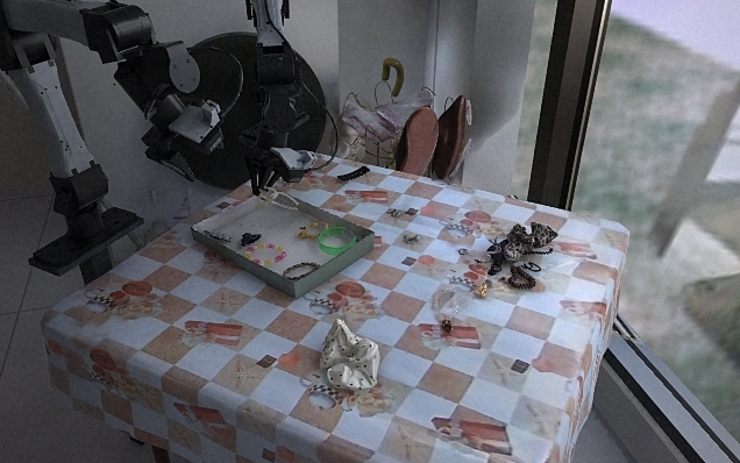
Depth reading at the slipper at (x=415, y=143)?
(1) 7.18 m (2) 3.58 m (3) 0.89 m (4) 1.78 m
(4) 1.78 m
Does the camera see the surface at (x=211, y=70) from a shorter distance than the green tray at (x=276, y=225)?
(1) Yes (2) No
(2) No
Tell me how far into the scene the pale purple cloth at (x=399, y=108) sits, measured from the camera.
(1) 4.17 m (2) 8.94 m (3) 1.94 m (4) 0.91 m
(3) 1.94 m
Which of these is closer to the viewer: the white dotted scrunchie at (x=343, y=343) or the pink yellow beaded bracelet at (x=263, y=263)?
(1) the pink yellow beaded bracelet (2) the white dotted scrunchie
(2) the white dotted scrunchie
